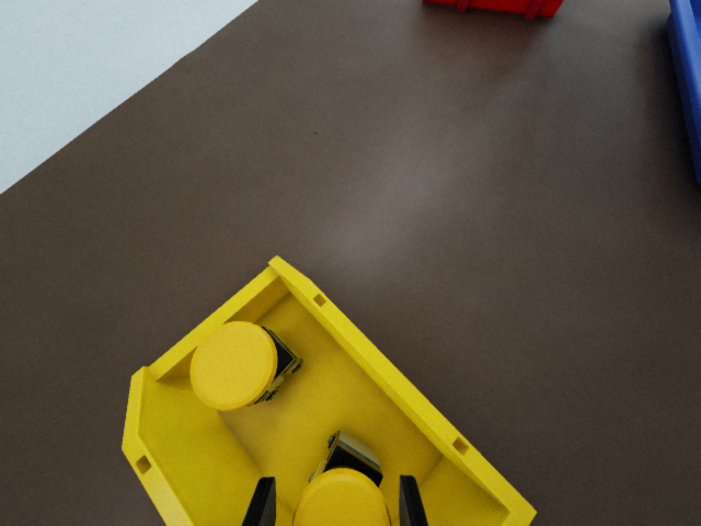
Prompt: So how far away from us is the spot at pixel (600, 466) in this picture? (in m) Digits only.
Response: 0.183

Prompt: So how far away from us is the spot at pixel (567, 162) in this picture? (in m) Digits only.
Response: 0.272

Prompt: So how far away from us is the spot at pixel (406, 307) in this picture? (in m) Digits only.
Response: 0.221

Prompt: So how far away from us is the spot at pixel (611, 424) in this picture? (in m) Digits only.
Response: 0.191

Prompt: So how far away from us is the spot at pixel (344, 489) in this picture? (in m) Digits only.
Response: 0.111

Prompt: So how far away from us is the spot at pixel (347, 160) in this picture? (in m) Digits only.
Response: 0.273

